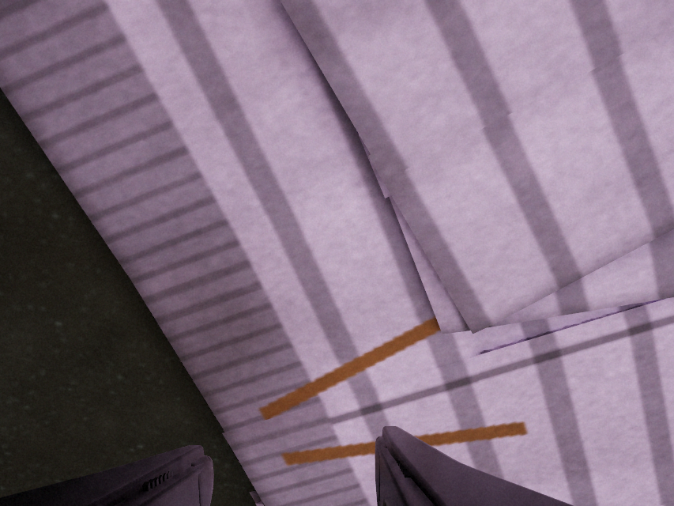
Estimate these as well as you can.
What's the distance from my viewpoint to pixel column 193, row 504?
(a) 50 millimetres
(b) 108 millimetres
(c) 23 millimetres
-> b
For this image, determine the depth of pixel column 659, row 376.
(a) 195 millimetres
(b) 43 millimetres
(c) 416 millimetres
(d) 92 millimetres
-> a
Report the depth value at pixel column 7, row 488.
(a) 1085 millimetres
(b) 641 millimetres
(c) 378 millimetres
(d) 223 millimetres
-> d
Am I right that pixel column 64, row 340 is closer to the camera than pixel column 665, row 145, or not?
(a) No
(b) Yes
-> a
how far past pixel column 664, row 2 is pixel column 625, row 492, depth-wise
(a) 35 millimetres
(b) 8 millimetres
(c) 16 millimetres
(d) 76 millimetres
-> d
